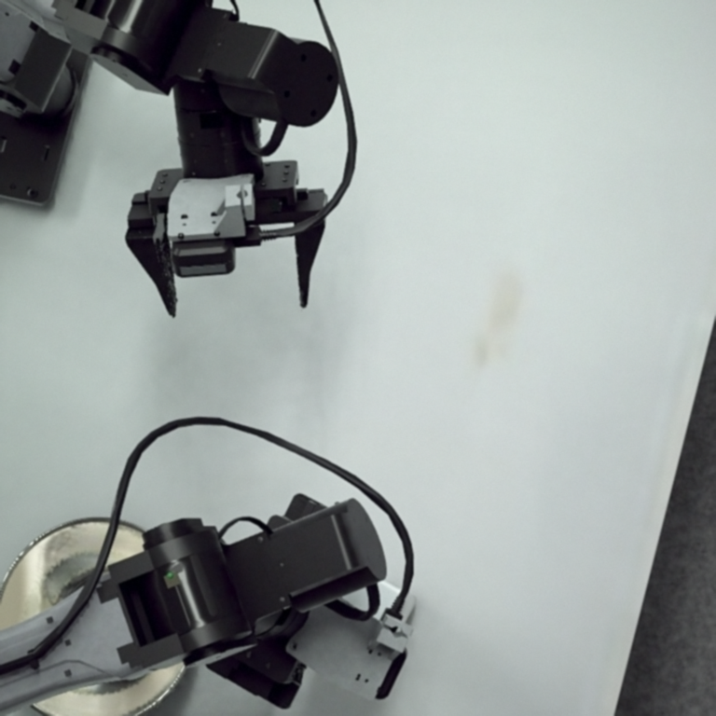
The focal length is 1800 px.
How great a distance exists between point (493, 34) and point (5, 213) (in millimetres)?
460

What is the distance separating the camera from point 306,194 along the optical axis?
1.263 meters

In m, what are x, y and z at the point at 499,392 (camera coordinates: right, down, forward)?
(0.120, 0.029, 1.526)

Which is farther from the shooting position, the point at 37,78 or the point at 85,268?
the point at 85,268

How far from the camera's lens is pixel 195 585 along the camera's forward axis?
3.545 ft

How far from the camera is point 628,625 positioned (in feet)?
4.864

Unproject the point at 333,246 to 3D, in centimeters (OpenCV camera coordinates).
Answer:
(-2.1, -9.7, 156.3)

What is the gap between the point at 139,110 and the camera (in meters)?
1.604

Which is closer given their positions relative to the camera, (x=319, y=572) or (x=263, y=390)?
(x=319, y=572)

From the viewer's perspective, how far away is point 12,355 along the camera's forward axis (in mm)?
1580

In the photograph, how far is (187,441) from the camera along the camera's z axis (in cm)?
154.9

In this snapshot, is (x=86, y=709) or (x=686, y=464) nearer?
(x=86, y=709)

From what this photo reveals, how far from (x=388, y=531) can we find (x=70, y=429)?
0.955 feet

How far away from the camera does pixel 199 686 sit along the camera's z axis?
1.514 meters

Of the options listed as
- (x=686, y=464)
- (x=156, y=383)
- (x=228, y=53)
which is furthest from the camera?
(x=686, y=464)

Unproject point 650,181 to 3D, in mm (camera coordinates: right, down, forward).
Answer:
(250, -151, 1541)

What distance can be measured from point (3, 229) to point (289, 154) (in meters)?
0.264

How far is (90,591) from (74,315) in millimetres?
536

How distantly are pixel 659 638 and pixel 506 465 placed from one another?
31.44 inches

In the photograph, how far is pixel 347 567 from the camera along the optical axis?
3.650 feet

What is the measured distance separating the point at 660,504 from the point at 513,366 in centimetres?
16.9

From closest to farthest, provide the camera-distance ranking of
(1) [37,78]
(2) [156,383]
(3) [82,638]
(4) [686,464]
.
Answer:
(3) [82,638]
(1) [37,78]
(2) [156,383]
(4) [686,464]

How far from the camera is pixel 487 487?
4.968 feet
